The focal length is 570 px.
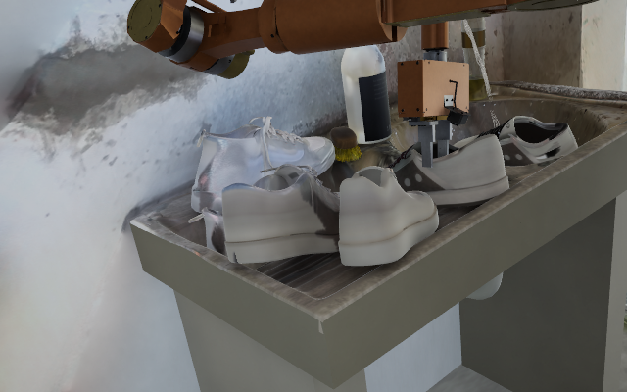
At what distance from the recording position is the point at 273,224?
0.76 metres

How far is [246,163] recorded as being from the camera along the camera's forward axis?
1.00m

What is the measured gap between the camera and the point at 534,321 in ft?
5.10

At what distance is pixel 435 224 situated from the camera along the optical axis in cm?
83.3

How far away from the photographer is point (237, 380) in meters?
1.01

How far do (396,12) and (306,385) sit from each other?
0.52m

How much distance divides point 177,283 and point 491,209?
51.7cm

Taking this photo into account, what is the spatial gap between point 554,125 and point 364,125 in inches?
15.44

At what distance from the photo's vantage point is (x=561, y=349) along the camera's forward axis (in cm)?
151.4

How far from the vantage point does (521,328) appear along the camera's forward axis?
1598mm

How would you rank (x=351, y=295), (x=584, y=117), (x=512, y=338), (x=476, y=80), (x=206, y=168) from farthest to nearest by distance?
(x=512, y=338) > (x=476, y=80) > (x=584, y=117) > (x=206, y=168) > (x=351, y=295)

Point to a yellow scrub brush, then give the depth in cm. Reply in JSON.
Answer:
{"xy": [347, 140], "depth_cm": 115.7}

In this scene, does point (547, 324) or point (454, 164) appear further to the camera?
point (547, 324)

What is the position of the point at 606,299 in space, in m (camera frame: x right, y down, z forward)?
(0.694, 0.244, 1.359)

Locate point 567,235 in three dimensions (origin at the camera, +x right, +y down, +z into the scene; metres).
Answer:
(0.612, 0.095, 1.382)

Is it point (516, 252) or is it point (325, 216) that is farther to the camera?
point (516, 252)

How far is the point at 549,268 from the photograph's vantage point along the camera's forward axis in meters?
1.46

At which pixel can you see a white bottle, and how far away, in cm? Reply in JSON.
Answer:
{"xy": [358, 85], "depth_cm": 119.4}

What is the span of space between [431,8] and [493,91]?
104.1 centimetres
